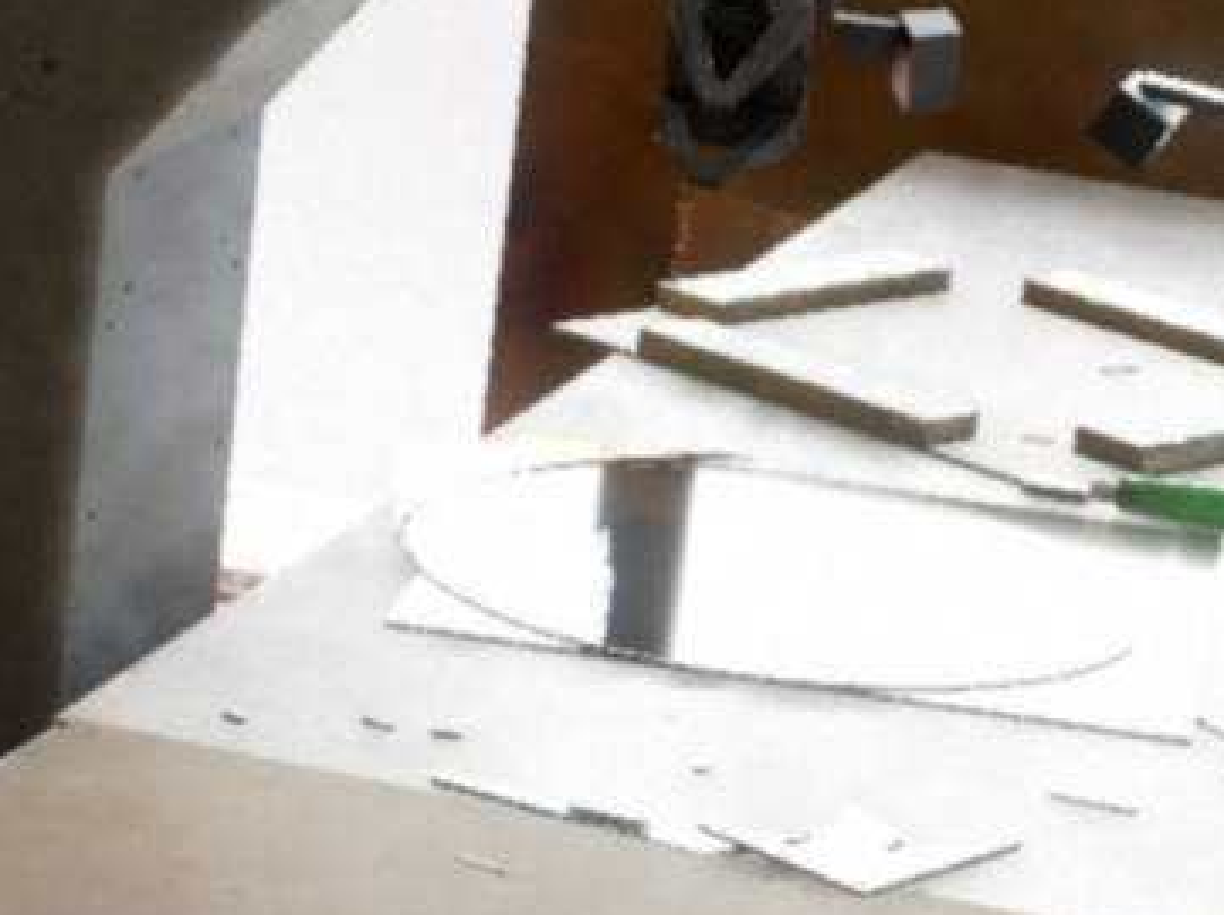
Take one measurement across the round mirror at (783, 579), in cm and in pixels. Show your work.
Actual size ≈ 31.1 cm
Endpoints: (403, 537), (1149, 620)
Apparent size = √((1149 − 403)² + (620 − 537)²) = 751 px
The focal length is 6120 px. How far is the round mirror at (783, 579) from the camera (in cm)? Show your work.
Distance from the camera = focal length × actual size ÷ apparent size = 6120 × 31.1 ÷ 751 = 253.4 cm
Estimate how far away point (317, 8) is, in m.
2.392
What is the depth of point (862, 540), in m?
2.616
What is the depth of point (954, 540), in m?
2.629
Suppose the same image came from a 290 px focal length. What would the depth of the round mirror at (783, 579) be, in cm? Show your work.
Distance from the camera = focal length × actual size ÷ apparent size = 290 × 31.1 ÷ 751 = 12.0 cm
